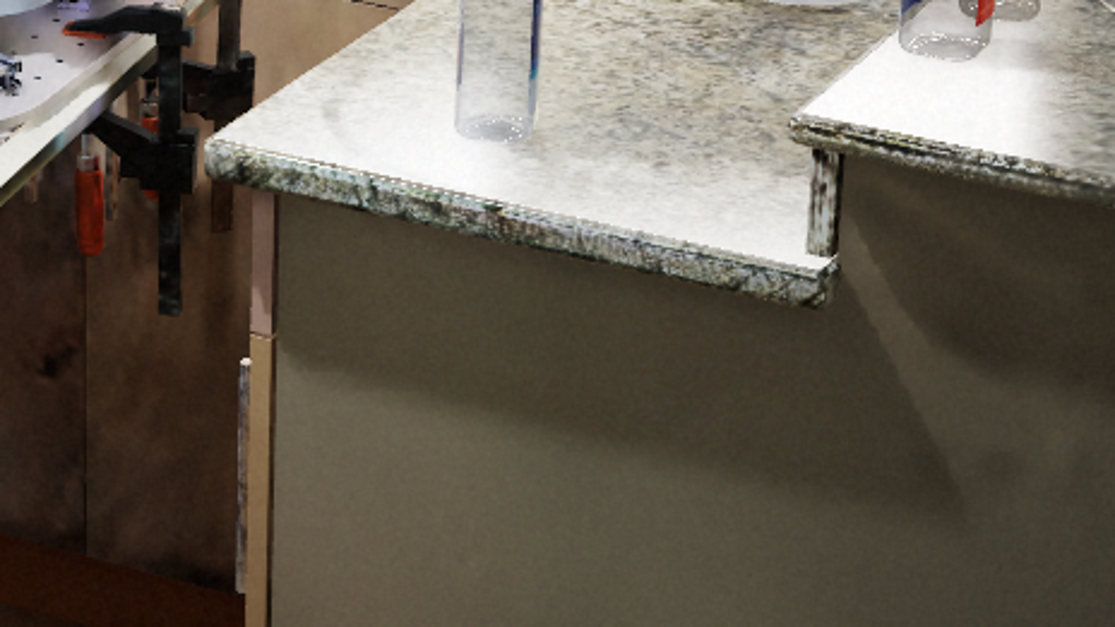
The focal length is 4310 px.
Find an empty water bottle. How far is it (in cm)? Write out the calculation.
Pixel: (493, 114)
Edge pixels: (456, 34), (540, 38)
Span in pixels = √((540 − 456)² + (38 − 34)²) = 84 px
True span ≈ 6.3 cm
Depth = focal length × true span ÷ span in pixels = 4310 × 6.3 ÷ 84 = 323.2 cm
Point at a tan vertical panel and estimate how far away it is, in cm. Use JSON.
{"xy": [251, 392], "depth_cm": 333.8}
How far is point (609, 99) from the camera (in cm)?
334.8
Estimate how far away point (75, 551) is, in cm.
419.4
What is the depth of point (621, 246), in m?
3.113
